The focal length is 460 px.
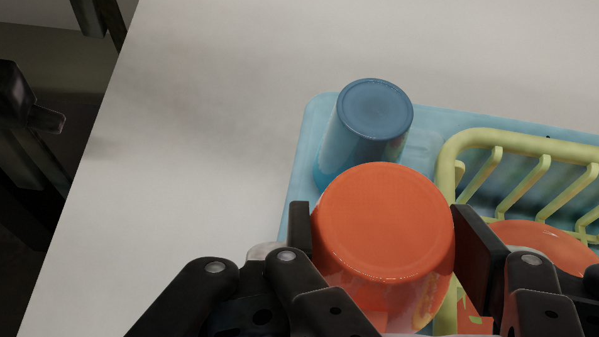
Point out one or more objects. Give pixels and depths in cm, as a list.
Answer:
- yellow green drying rack [445, 160]: 22.9 cm

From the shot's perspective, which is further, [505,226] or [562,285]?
[505,226]

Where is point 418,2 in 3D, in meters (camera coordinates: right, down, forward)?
(0.116, -0.161, 0.446)

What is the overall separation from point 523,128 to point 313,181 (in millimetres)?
122

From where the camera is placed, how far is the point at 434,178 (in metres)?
0.23

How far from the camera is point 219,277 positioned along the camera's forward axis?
11.2 centimetres

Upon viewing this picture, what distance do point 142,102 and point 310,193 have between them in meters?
0.20

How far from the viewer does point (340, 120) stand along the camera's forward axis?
179mm

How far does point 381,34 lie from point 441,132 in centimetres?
20.2

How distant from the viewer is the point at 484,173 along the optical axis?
25.1 cm

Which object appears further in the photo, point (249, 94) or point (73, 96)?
point (73, 96)

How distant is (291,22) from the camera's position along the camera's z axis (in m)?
0.42

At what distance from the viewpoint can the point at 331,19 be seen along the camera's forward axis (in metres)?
0.43

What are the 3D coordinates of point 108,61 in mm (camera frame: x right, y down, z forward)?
(-506, -282, 1218)

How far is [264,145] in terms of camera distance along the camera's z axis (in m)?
0.35

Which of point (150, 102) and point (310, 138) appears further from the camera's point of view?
point (150, 102)

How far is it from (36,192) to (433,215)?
0.62 metres

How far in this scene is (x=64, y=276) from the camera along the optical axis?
29.3 cm
